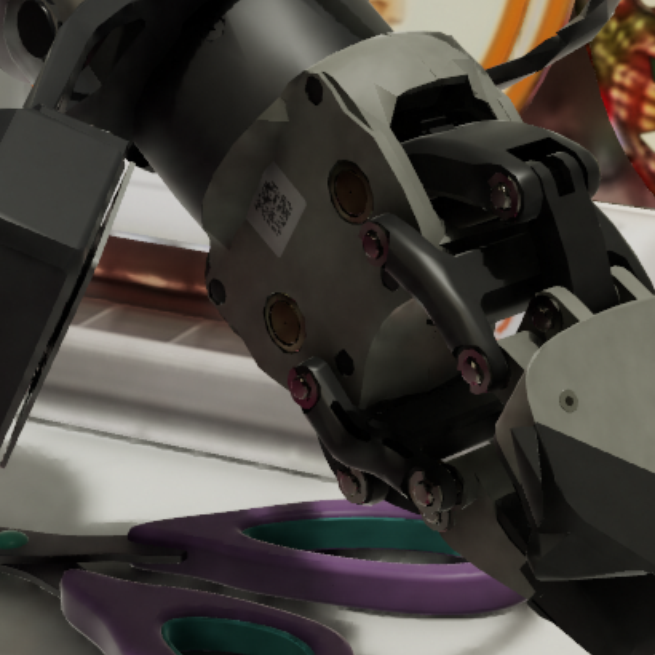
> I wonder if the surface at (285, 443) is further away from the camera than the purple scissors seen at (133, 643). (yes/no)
Yes.
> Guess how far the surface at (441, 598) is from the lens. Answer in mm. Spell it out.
Seven hundred one millimetres.
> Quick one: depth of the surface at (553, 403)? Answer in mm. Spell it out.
Five hundred forty-two millimetres.
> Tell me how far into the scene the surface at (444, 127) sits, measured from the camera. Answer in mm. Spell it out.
Five hundred eighty-two millimetres.
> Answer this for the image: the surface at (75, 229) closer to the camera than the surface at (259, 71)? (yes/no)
Yes.
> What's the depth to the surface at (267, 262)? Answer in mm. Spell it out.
Six hundred five millimetres.
